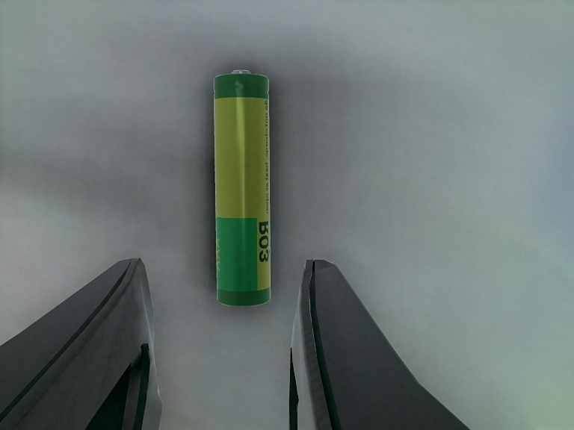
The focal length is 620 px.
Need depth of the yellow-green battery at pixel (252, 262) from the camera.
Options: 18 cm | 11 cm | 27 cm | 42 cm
11 cm
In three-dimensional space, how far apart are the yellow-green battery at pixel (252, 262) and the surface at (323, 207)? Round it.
2 cm
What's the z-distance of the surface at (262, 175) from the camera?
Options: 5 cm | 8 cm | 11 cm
11 cm
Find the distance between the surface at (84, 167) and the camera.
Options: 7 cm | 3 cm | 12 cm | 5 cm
12 cm
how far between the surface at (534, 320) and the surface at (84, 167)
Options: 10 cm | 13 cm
10 cm
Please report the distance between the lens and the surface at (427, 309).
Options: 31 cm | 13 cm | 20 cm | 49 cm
13 cm
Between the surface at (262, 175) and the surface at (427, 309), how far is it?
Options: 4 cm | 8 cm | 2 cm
4 cm
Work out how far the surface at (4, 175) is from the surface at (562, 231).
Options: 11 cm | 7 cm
11 cm
